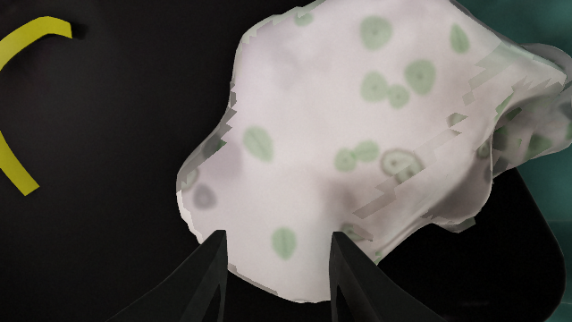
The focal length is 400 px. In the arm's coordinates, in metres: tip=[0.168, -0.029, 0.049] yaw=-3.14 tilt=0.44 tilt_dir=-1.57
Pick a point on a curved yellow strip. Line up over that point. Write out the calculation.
Curved yellow strip: pixel (25, 31)
Where the gripper would land: (278, 193)
Gap right in the image ~ -0.152 m
Gap up in the image ~ 0.087 m
Image right, in the arm's axes = (cos(yaw), sin(yaw)) = (cos(-3.14), sin(-3.14)) = (-1.000, -0.002)
Image up, in the arm's axes = (-sin(yaw), cos(yaw)) = (0.002, -1.000)
Move = gap right * image right + gap up * image up = -0.152 * (-1.000, -0.002) + 0.087 * (0.002, -1.000) = (0.152, -0.087) m
New position = tip + move = (0.168, -0.029) + (0.152, -0.087) = (0.320, -0.116) m
Length of the move = sqrt(0.152**2 + (-0.087)**2) = 0.175 m
Lined up before moving (within 0.02 m)? 0.175 >= 0.02, so no
